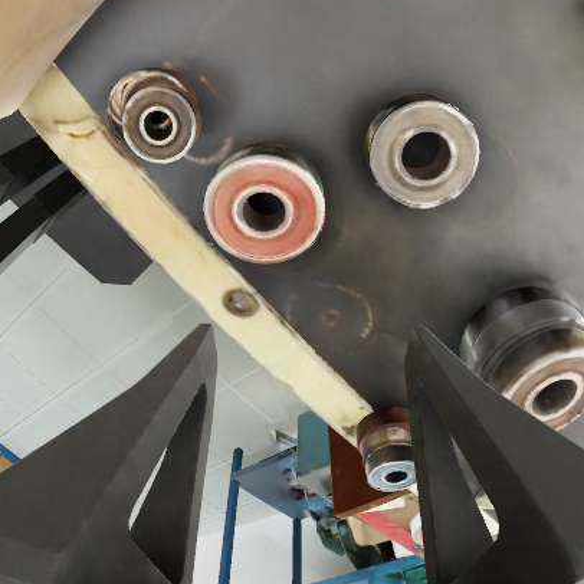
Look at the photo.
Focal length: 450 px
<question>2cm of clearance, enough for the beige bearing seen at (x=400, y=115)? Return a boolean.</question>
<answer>False</answer>
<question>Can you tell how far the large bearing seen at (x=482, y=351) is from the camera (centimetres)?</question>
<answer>Roughly 15.3cm</answer>
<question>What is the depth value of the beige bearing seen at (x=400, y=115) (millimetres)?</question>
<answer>Roughly 125mm</answer>
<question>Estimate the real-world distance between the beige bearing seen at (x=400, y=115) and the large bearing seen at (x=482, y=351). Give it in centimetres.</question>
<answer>Roughly 8.9cm</answer>
